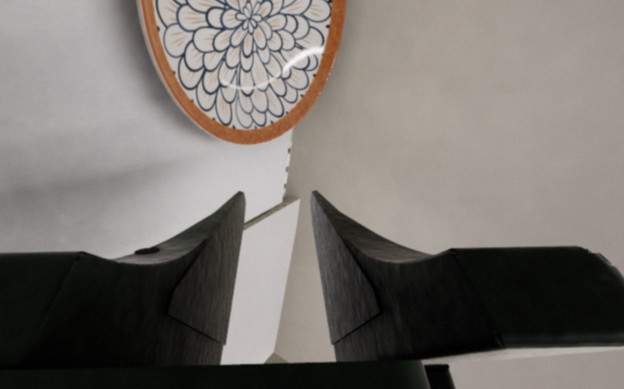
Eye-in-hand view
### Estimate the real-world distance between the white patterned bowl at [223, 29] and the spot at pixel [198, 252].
Around 183mm.

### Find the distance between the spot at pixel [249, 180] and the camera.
Maybe 300mm.

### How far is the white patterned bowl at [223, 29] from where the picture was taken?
182mm from the camera.

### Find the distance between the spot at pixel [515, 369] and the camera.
It's 394mm away.

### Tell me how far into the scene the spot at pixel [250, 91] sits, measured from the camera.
Roughly 227mm from the viewpoint.

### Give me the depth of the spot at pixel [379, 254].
That's 68mm.

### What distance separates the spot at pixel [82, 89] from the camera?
Roughly 136mm.

